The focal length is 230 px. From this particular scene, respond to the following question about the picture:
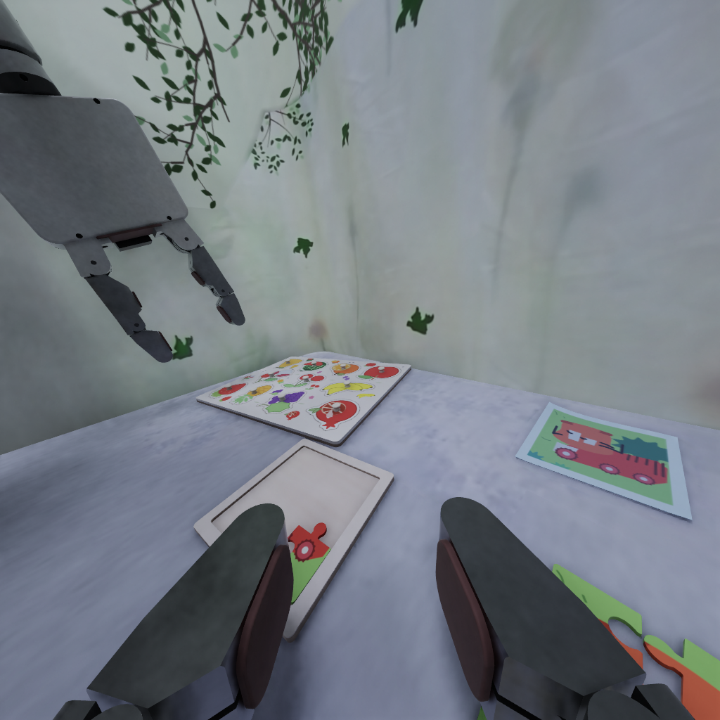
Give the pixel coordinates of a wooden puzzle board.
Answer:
(335, 489)

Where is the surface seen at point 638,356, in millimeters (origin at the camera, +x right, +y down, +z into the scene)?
(276, -3, 230)

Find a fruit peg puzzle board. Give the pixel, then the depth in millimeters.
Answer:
(289, 418), 285 millimeters

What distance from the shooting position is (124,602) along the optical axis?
0.131 metres

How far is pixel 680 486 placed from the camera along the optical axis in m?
0.150

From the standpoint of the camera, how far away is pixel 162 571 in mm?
143

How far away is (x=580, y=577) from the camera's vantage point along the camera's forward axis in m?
0.116

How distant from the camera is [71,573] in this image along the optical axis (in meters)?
0.149

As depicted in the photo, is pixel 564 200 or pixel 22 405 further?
pixel 22 405

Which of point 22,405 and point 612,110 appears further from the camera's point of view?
point 22,405

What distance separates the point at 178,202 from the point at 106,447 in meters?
0.337

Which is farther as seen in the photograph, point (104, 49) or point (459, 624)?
point (104, 49)

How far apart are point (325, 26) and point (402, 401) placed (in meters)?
0.582

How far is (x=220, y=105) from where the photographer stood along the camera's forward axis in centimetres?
43.1

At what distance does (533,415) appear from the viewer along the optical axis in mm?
243

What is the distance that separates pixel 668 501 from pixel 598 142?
29.2 centimetres

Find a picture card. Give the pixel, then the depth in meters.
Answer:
(615, 453), 0.183 meters

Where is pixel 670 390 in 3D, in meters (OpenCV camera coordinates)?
(0.297, 0.029, 0.222)

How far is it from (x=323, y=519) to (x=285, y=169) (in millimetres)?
638

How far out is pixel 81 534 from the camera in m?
0.175
